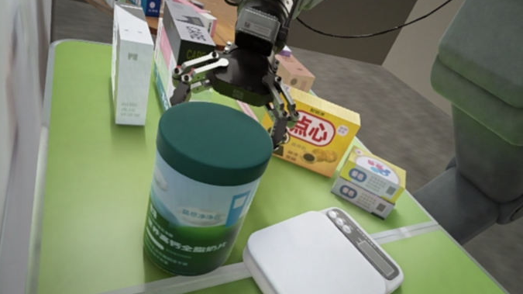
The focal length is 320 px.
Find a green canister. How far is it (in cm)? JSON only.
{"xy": [237, 142], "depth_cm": 28.5}
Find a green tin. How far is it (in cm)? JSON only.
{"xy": [177, 236], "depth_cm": 29.9}
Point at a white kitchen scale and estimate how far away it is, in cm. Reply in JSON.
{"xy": [312, 282], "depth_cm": 34.2}
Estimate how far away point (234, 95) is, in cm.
36.8
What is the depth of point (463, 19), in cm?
51.0
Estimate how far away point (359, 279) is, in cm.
36.7
